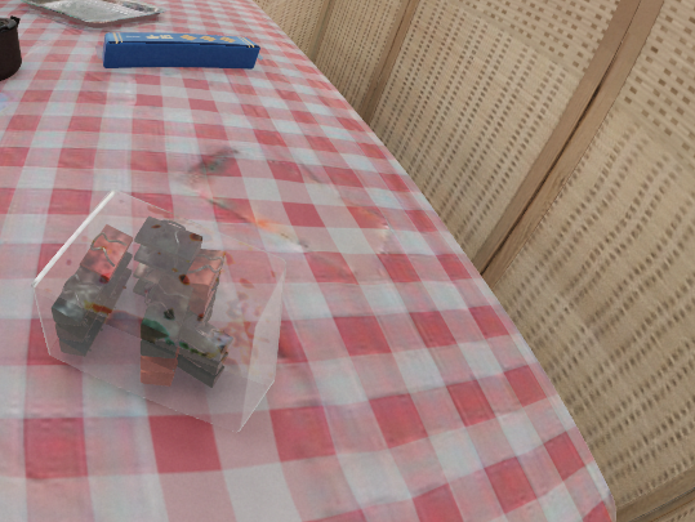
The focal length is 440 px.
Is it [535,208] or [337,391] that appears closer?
[337,391]

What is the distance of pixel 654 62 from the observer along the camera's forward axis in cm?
45.0

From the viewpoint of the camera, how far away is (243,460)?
19.4 centimetres

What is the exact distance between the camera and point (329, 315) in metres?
0.287

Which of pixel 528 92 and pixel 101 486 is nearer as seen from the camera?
pixel 101 486

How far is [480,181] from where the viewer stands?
748 mm

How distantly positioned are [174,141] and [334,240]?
0.585ft

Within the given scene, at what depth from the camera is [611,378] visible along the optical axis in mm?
555

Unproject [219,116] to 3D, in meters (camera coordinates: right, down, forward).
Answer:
(-0.134, -0.155, 0.434)

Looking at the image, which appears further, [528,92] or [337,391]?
[528,92]

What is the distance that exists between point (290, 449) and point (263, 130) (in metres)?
0.337

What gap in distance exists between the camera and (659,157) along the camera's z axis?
18.61 inches

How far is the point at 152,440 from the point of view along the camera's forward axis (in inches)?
7.18

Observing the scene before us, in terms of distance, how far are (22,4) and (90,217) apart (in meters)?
0.759

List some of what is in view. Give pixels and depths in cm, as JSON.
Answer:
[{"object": "long blue cookie package", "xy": [213, 47], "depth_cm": 50.5}, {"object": "clear container", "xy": [186, 320], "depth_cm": 17.3}]

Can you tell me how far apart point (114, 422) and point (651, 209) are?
63.0cm

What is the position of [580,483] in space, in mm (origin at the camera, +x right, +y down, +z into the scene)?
(171, 156, 254)

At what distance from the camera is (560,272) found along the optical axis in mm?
626
